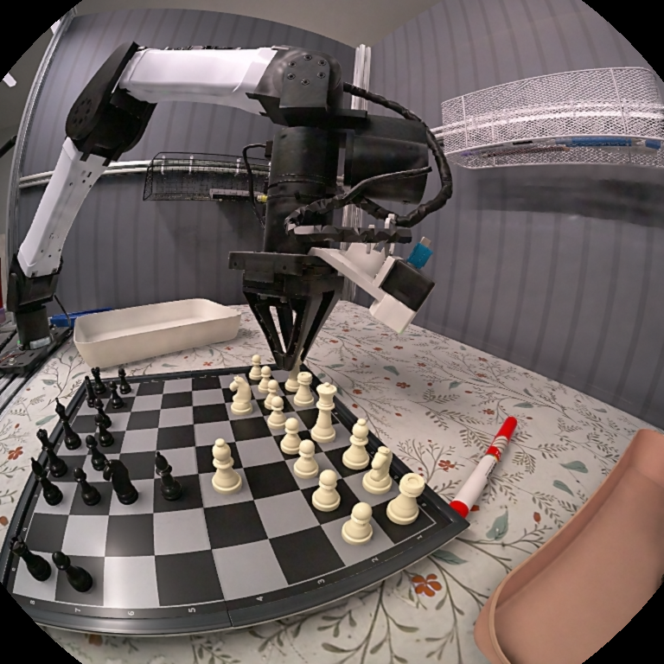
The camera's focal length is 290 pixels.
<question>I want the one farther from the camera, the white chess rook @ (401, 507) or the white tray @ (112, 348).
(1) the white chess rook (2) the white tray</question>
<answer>2</answer>
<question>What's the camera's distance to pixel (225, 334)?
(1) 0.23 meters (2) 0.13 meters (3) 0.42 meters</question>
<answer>3</answer>
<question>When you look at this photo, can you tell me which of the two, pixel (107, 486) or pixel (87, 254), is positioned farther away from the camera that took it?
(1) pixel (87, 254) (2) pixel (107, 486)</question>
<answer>1</answer>
